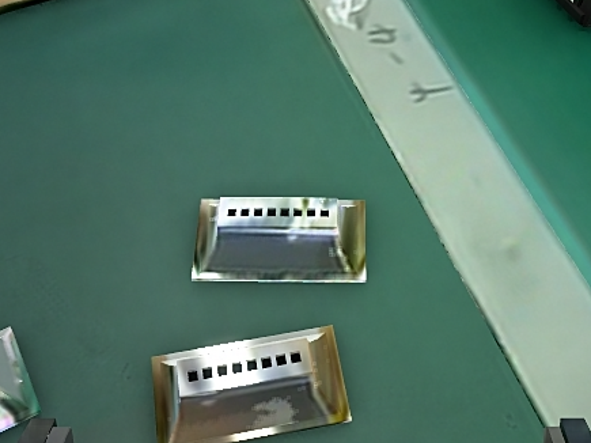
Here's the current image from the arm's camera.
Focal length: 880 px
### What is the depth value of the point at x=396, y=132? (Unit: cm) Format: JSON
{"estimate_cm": 35.6}

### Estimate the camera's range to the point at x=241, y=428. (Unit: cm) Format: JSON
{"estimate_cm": 29.2}

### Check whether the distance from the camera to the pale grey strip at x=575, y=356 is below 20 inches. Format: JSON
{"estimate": true}

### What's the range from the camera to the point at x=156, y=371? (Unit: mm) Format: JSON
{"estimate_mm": 305}

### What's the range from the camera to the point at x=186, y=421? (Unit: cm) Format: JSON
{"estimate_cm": 28.9}

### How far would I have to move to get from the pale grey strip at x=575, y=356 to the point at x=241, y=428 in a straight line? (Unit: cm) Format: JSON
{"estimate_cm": 11.6}

